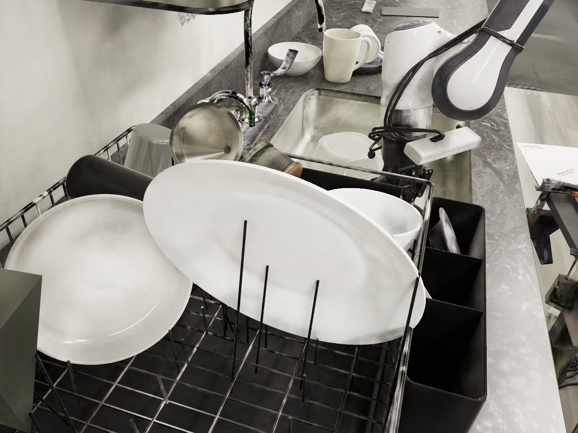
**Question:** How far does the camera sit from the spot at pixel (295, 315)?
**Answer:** about 480 mm

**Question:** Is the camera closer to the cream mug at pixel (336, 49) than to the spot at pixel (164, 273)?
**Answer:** no

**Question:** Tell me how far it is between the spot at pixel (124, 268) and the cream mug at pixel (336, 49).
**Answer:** about 885 mm

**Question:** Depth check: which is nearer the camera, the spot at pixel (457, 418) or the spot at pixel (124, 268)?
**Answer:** the spot at pixel (457, 418)

